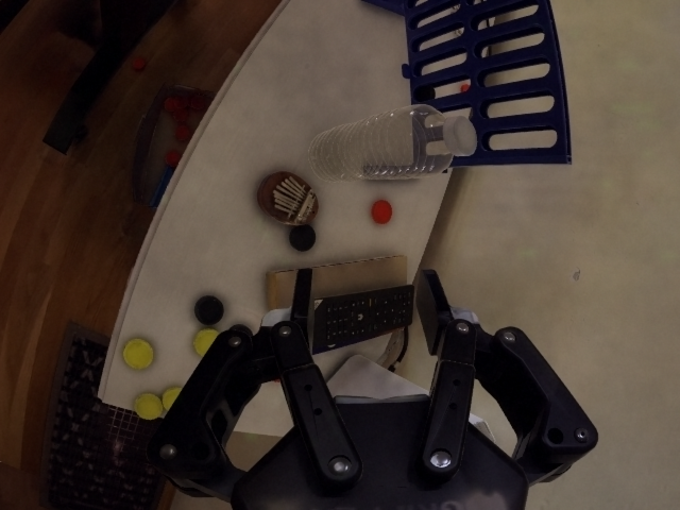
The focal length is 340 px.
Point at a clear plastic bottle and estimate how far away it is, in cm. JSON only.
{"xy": [361, 141], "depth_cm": 28.7}
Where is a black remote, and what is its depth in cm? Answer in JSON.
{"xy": [373, 319], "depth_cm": 39.8}
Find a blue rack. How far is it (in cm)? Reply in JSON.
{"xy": [455, 74], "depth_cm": 32.9}
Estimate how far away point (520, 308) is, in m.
0.39
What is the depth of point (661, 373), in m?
0.22
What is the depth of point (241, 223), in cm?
34.8
